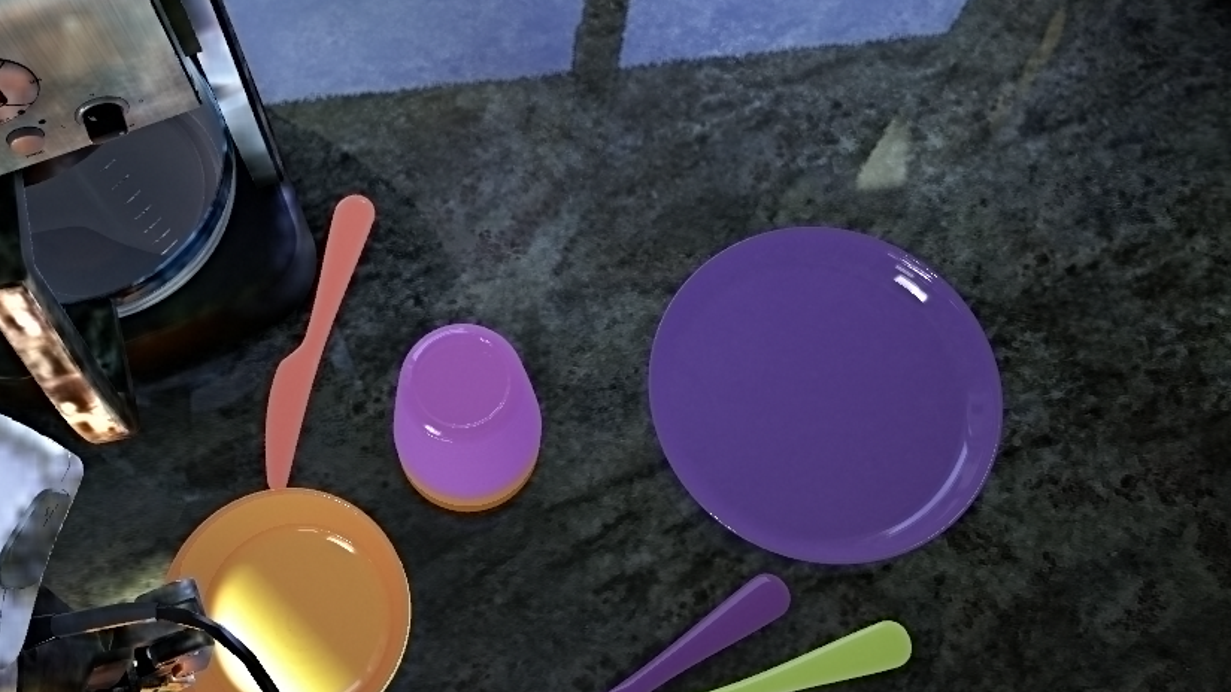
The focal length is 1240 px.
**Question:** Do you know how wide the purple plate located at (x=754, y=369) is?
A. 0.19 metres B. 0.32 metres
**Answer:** A. 0.19 metres

